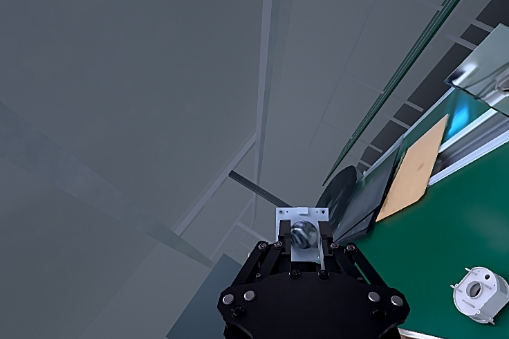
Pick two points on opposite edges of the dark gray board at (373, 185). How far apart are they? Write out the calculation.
Real size ≈ 53.4 cm
Endpoints: (351, 229), (400, 136)
Apparent size = √((400 − 351)² + (229 − 136)²) = 105 px
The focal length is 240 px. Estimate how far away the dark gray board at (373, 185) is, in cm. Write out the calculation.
Depth = focal length × real size ÷ apparent size = 240 × 53.4 ÷ 105 = 122.1 cm
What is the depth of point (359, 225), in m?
1.053
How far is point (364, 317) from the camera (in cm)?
10.7
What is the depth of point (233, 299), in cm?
11.6
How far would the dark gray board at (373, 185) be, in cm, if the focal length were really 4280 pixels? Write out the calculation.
Depth = focal length × real size ÷ apparent size = 4280 × 53.4 ÷ 105 = 2176.7 cm
